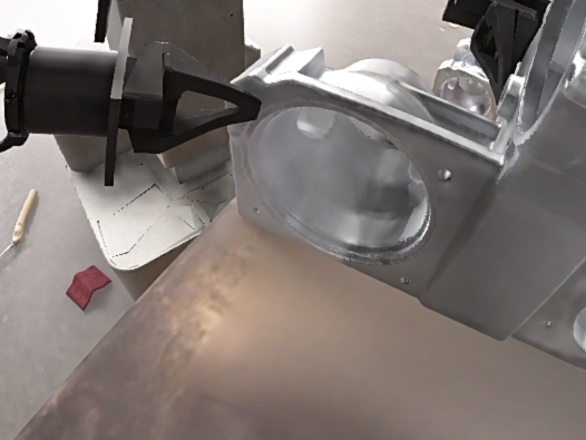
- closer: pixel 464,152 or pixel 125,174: pixel 464,152
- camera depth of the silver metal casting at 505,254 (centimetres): 26.0
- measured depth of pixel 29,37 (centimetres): 20.1
